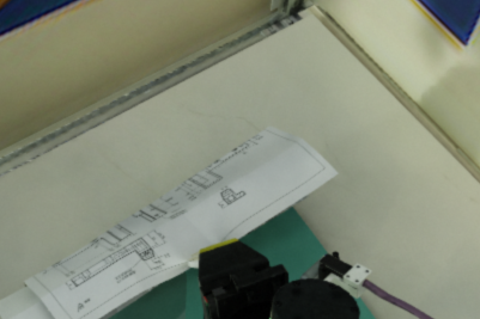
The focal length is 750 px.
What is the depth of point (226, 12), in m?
1.010
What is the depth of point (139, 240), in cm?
67.5
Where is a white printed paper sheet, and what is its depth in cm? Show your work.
Location: (242, 188)
Edge pixels: (50, 312), (311, 147)
Size in pixels = √((311 − 50)² + (312 − 147)²) = 309 px
Physical size ≈ 29.6 cm
Distance from the camera = focal length × physical size / size in pixels = 750 × 29.6 / 309 = 71.8 cm
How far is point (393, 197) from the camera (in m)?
0.907
